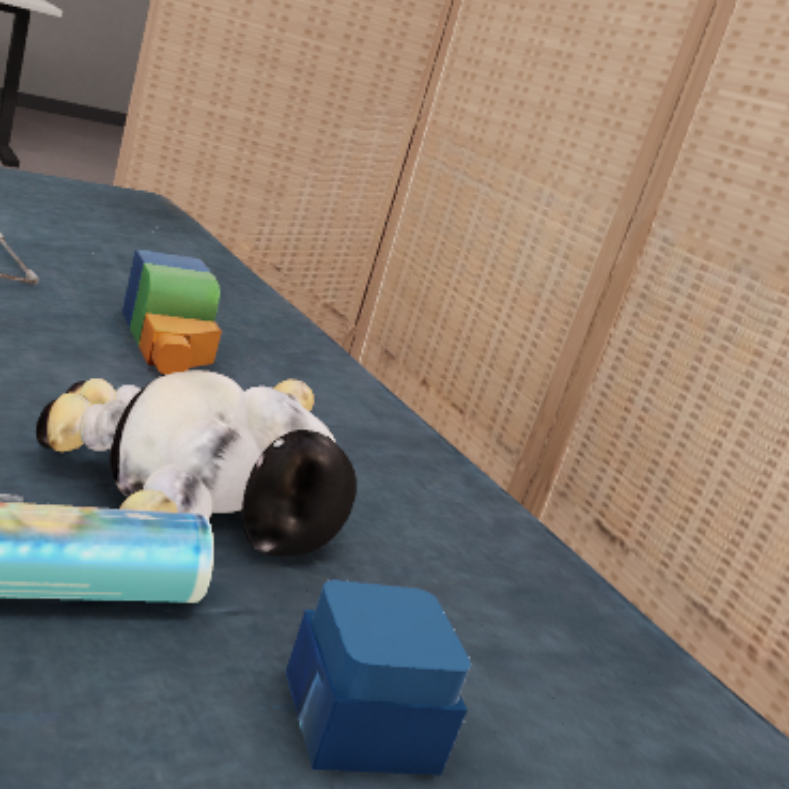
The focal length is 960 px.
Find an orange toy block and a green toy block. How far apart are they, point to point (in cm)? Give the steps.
Orange toy block: at (165, 347), depth ≈ 76.4 cm
Green toy block: at (191, 289), depth ≈ 82.3 cm
Offset in the image plane ≈ 5.1 cm
Depth offset = 82.3 - 76.4 = 5.9 cm
Total distance = sqrt(offset in the image plane^2 + depth offset^2) = sqrt(5.1^2 + 5.9^2) = 7.8 cm
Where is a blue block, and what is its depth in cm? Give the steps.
Pixel: (400, 657)
Opposite edges: (373, 771), (382, 586)
Size in the image = sqrt((382 - 373)^2 + (771 - 586)^2) = 185 px
Actual size ≈ 8.1 cm
Depth = focal length * actual size / size in the image = 960 * 8.1 / 185 = 42.0 cm
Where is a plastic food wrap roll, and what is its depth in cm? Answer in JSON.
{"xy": [155, 557], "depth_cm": 47.3}
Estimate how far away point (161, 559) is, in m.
0.474
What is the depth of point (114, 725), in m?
0.410
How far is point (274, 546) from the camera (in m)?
0.559
